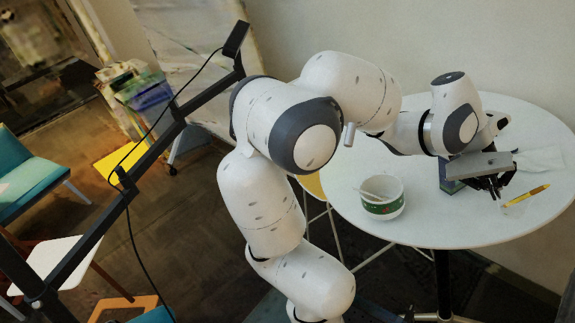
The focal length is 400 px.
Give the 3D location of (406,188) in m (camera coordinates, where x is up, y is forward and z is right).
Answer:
(-0.078, 1.185, 0.350)

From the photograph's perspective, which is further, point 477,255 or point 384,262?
point 384,262

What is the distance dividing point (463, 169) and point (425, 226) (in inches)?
9.79

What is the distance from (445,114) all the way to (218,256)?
6.926 ft

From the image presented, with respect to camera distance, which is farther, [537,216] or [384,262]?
[384,262]

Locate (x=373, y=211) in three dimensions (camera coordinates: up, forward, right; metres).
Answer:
(-0.136, 1.079, 0.232)

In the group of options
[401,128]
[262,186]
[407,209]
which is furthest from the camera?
[407,209]

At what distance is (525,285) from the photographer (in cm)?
189.1

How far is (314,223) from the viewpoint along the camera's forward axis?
103.45 inches

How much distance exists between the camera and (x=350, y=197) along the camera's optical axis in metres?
1.216

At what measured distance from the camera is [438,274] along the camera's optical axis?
5.288 feet

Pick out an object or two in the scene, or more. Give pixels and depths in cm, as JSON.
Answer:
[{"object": "yellow pen", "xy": [523, 197], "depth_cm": 94.8}]

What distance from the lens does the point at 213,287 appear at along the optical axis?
2437 mm

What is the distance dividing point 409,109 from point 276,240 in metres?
1.022

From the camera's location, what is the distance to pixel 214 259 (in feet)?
8.587

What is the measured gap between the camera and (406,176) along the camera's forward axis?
1224 millimetres

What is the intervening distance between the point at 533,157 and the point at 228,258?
6.284 ft

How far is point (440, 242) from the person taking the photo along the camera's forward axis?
1005 mm
